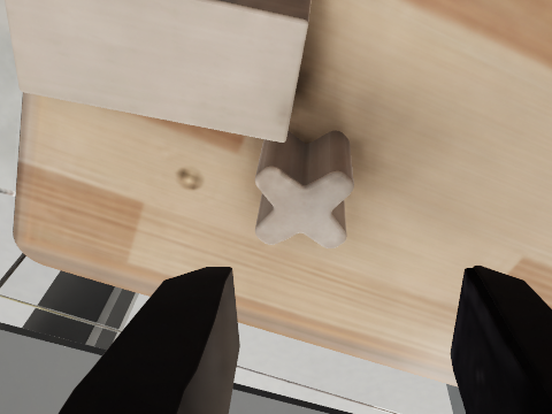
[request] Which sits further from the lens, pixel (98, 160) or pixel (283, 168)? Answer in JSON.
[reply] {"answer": "pixel (98, 160)"}
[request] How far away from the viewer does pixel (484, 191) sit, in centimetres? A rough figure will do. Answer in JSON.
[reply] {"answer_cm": 15}
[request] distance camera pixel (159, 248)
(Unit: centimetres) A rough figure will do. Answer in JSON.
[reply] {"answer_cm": 17}
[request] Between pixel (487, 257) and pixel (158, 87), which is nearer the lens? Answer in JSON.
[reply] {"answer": "pixel (158, 87)"}
